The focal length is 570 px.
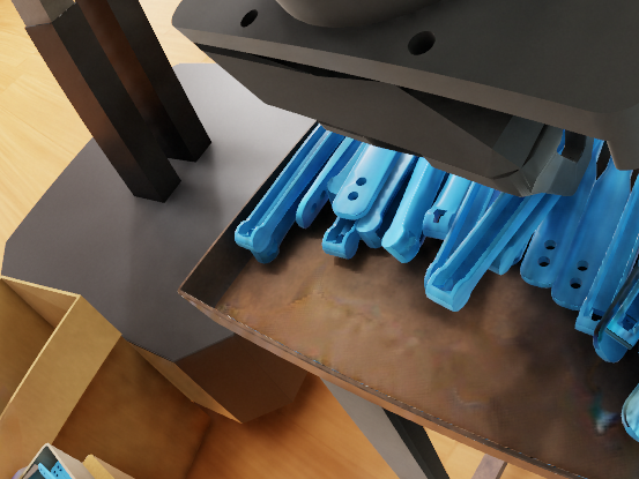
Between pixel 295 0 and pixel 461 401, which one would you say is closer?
pixel 295 0

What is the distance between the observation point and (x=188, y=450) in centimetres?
87.6

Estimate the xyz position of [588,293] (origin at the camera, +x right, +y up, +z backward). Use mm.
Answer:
(69, -14, -135)

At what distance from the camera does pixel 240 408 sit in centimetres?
82.2

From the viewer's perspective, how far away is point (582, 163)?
0.479 ft

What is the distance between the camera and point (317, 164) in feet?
0.626

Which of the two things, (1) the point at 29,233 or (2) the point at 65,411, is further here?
(1) the point at 29,233

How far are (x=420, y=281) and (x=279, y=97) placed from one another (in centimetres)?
7.2

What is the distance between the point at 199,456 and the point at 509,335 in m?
0.854

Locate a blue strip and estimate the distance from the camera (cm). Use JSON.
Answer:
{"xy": [306, 157], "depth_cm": 19.5}

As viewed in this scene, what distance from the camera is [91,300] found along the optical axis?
2.703 ft

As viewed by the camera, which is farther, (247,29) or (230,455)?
(230,455)

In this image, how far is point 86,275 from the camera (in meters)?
0.865

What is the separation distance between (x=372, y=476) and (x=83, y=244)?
1.948 ft

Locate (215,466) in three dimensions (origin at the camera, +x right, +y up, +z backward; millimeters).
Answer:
(-177, -365, -868)

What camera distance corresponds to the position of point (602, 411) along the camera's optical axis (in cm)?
12.2

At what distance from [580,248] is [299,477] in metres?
0.764

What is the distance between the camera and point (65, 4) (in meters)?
0.672
